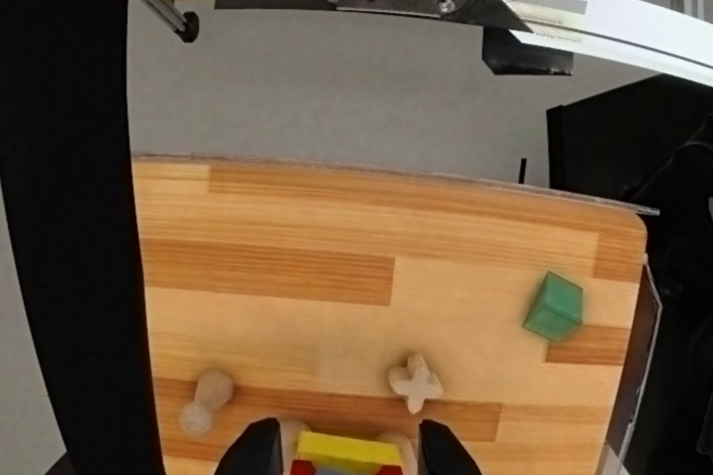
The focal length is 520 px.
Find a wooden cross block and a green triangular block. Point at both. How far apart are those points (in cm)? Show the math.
Wooden cross block: pixel (403, 381), depth ~ 30.6 cm
Green triangular block: pixel (545, 313), depth ~ 30.9 cm
Offset in the image plane ~ 9.8 cm
Depth offset = 30.9 - 30.6 = 0.3 cm
Distance = sqrt(offset in the image plane**2 + depth offset**2) = sqrt(9.8**2 + 0.3**2) = 9.8 cm
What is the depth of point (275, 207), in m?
0.305
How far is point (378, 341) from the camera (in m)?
0.326
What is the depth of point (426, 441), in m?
0.180
